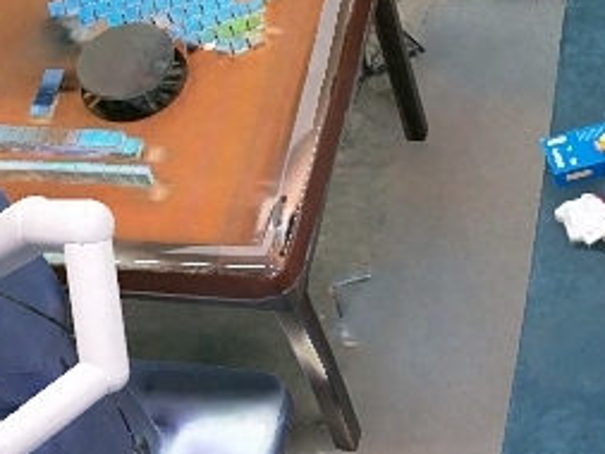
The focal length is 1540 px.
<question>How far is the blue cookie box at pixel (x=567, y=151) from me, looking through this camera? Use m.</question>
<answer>Approx. 3.04 meters.</answer>
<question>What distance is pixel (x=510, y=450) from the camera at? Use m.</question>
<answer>Approx. 2.75 meters.</answer>
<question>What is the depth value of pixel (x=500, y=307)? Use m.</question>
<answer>Approx. 3.81 meters.</answer>
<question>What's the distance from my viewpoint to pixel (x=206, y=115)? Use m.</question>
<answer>Approx. 3.39 meters.</answer>
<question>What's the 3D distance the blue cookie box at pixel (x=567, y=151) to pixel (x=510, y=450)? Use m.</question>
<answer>Approx. 0.64 meters.</answer>
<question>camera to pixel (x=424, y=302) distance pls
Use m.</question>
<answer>Approx. 3.87 meters.</answer>
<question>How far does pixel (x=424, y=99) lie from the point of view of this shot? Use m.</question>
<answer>Approx. 4.26 meters.</answer>
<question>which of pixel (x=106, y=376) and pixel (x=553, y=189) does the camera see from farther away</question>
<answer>Pixel (x=553, y=189).</answer>
